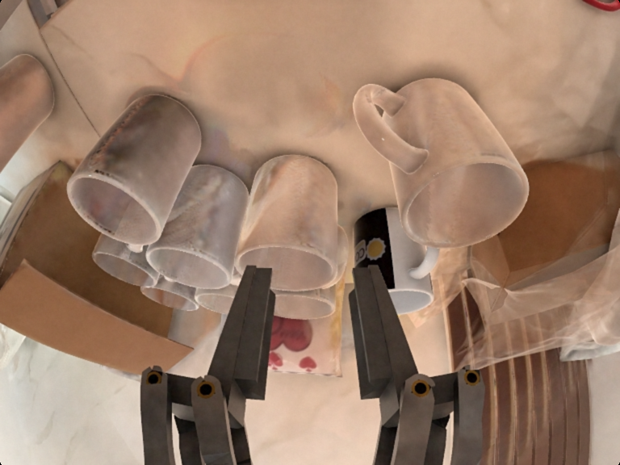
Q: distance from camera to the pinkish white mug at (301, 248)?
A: 171 mm
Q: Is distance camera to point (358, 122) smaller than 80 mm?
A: No
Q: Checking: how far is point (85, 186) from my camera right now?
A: 150 mm
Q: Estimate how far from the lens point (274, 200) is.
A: 191 mm
